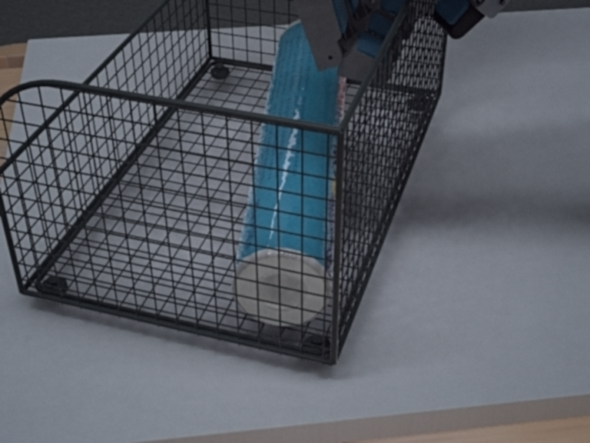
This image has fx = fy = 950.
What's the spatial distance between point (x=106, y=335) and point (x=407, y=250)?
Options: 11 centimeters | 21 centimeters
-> 21 centimeters
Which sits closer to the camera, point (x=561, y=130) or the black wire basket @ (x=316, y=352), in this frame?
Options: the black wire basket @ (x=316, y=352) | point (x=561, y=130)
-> the black wire basket @ (x=316, y=352)
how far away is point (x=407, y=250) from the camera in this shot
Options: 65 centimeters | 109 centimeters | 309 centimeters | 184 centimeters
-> 65 centimeters
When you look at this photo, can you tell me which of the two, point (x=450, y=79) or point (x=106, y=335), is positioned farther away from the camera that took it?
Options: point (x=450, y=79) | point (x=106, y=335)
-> point (x=450, y=79)
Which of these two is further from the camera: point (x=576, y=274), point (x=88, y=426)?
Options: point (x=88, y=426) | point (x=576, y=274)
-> point (x=576, y=274)
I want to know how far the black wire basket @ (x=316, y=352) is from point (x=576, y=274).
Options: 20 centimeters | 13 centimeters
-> 20 centimeters
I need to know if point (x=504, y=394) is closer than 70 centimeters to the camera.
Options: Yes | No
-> Yes
